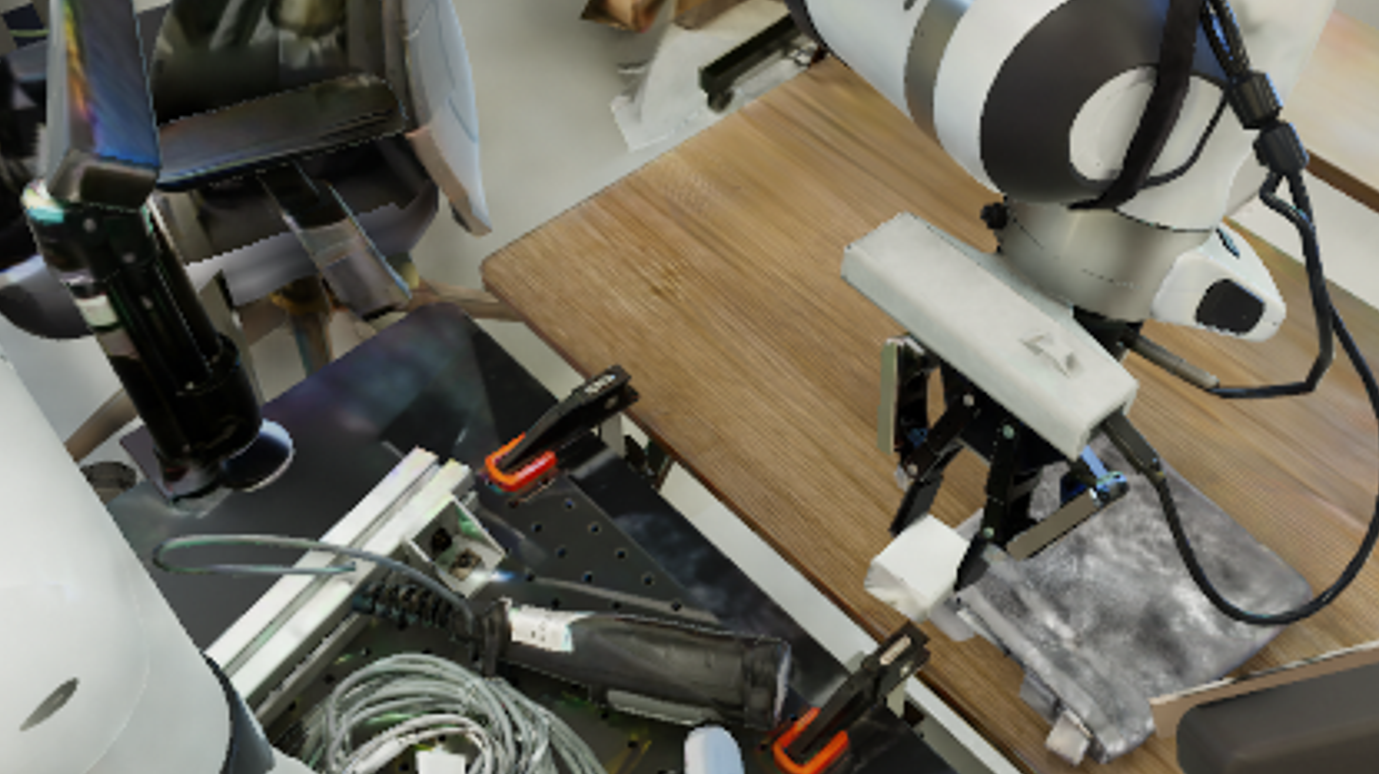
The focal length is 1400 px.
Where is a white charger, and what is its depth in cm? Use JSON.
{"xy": [918, 586], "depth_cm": 70.6}
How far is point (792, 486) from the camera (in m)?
0.902
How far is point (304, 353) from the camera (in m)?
1.707
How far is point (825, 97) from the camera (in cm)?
113.5
